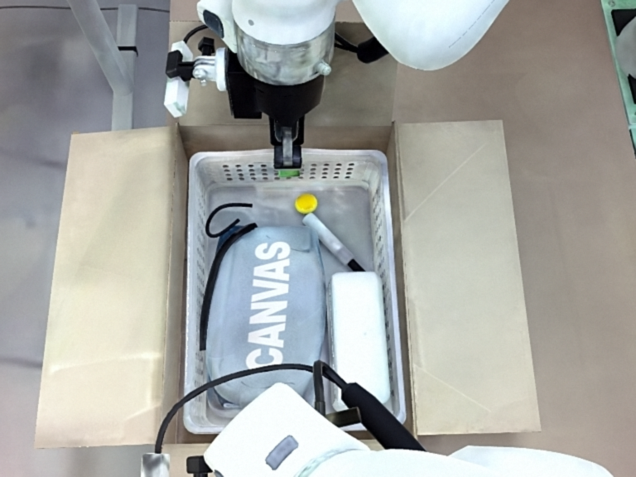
1. how far the black-tipped white marker at (313, 222) from the blue-grey canvas pouch at (249, 304)
Measure in centimeters.
13.0cm.
2. Quick one: depth of the blue-grey canvas pouch at (249, 304) in centimeters?
76.5cm.
3. Can you measure the spot at pixel (114, 82) to the spot at pixel (411, 80) in centimeters?
112.5cm.
4. From the spot at pixel (221, 475), how far is the spot at pixel (627, 148) in centimeters?
73.8cm.
